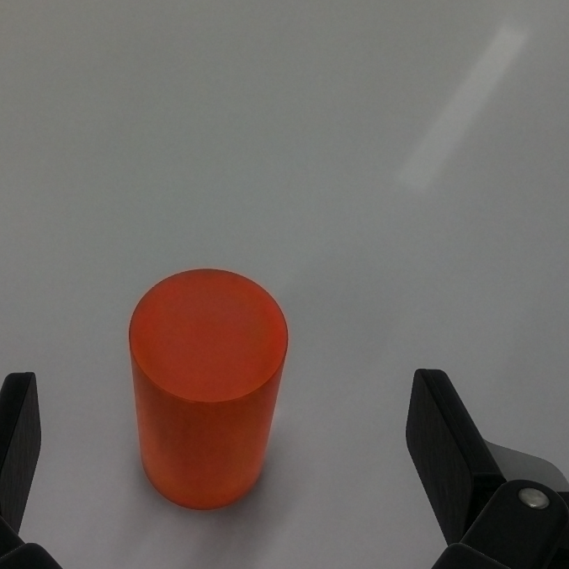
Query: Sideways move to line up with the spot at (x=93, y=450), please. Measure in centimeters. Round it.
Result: Probably 4 cm to the left.
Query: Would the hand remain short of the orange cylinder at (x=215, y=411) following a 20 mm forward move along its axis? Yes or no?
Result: no
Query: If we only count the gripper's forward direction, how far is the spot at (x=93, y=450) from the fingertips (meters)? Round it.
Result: Approximately 0.06 m.
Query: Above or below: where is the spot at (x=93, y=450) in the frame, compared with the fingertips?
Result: The spot at (x=93, y=450) appears below the fingertips in the frame.
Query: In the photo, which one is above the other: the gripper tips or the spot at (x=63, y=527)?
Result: In the photo, the gripper tips are above the spot at (x=63, y=527).
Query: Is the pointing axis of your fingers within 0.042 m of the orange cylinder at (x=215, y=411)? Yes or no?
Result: yes
